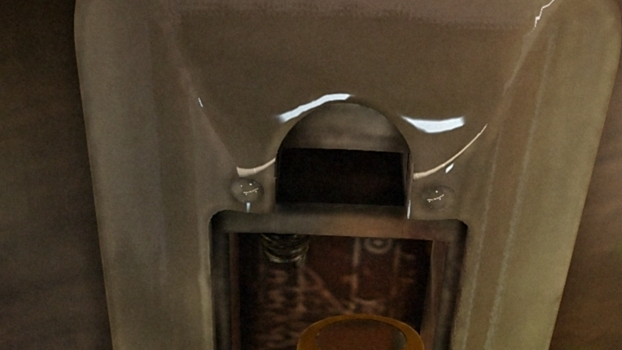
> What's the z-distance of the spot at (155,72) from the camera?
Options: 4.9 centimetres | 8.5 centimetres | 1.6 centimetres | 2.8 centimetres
8.5 centimetres
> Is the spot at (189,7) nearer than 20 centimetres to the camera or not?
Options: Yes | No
Yes
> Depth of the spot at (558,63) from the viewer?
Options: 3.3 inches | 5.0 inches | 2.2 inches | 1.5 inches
3.3 inches
